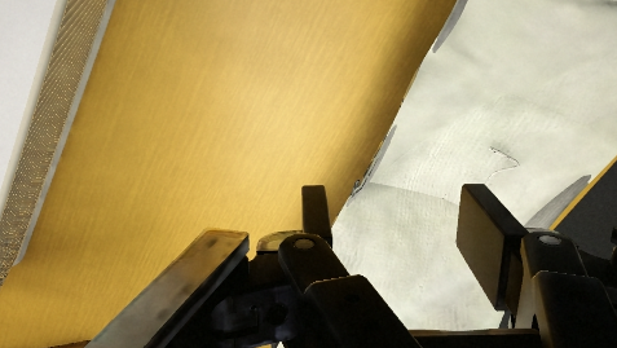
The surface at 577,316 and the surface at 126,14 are 34.3cm apart.
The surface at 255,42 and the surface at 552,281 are 31.5cm apart.
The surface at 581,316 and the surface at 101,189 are 40.5cm apart.
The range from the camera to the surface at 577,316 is 9.3cm.
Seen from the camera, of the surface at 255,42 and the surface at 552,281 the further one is the surface at 255,42.
